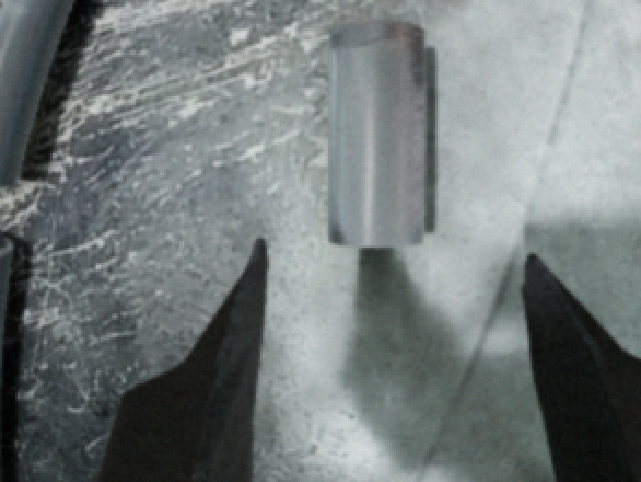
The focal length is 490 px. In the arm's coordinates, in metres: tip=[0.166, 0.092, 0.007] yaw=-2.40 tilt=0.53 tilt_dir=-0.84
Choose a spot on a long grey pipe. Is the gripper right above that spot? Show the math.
Long grey pipe: pixel (16, 71)
Where the gripper would land: (382, 236)
Offset right in the image ~ -0.102 m
Offset up in the image ~ 0.045 m
Image right, in the arm's axes = (cos(yaw), sin(yaw)) = (cos(-2.40), sin(-2.40)) = (-0.737, -0.675)
Image up, in the arm's axes = (-sin(yaw), cos(yaw)) = (0.675, -0.737)
Move = offset right * image right + offset up * image up = -0.102 * (-0.737, -0.675) + 0.045 * (0.675, -0.737) = (0.106, 0.036) m
Target = tip + move = (0.166, 0.092) + (0.106, 0.036) = (0.272, 0.128) m
Length of the move = sqrt(0.106**2 + 0.036**2) = 0.112 m
Lined up (within 0.02 m)? 0.112 >= 0.02, so no
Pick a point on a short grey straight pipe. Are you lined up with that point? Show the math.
Short grey straight pipe: pixel (370, 189)
Where the gripper would land: (382, 236)
Offset right in the image ~ -0.003 m
Offset up in the image ~ 0.011 m
Image right, in the arm's axes = (cos(yaw), sin(yaw)) = (cos(-2.40), sin(-2.40)) = (-0.737, -0.675)
Image up, in the arm's axes = (-sin(yaw), cos(yaw)) = (0.675, -0.737)
Move = offset right * image right + offset up * image up = -0.003 * (-0.737, -0.675) + 0.011 * (0.675, -0.737) = (0.010, -0.006) m
Target = tip + move = (0.166, 0.092) + (0.010, -0.006) = (0.176, 0.086) m
Length of the move = sqrt(0.010**2 + (-0.006)**2) = 0.012 m
Lined up (within 0.02 m)? 0.012 < 0.02, so yes
